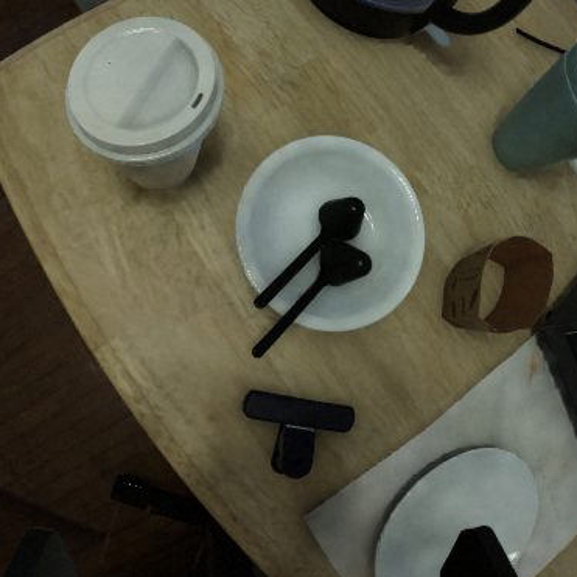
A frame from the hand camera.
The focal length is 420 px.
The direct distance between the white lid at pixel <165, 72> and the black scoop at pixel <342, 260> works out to 0.166 meters.
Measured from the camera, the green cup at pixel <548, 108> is 0.269 meters away.
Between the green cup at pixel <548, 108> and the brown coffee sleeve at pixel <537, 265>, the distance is 0.130 meters.
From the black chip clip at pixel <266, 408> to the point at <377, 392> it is 0.091 meters.
